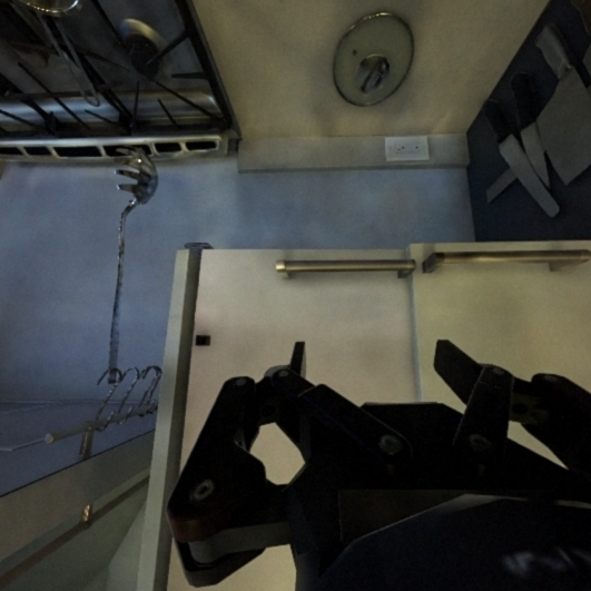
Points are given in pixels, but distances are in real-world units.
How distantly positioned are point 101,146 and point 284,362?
869 millimetres

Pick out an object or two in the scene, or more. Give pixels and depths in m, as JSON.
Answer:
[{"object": "glass pot lid", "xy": [364, 66], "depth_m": 0.538}, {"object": "carving knife", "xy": [525, 111], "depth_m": 0.451}, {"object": "cleaver", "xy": [585, 133], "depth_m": 0.339}]

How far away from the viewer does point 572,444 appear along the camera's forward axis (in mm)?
74

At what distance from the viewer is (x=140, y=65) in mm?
613

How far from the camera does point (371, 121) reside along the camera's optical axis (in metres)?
0.685

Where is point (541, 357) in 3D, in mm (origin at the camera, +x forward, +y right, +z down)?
(245, 294, 76)

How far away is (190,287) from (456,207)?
0.722m

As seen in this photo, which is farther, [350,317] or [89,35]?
[89,35]

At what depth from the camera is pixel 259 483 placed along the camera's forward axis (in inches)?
2.37

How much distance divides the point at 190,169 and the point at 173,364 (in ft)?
2.276

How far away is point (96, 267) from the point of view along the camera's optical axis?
0.753m

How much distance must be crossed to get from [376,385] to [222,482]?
10.19 inches

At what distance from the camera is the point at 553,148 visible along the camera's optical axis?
15.39 inches

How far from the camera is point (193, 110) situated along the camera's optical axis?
2.326 ft

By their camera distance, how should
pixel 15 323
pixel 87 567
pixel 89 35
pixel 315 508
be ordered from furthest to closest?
pixel 15 323, pixel 89 35, pixel 87 567, pixel 315 508

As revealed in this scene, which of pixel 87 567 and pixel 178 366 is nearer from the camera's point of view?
pixel 178 366

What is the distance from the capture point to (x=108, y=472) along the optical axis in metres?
0.290

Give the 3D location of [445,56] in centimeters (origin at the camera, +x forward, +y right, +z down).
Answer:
(52.9, 33.8, -51.7)
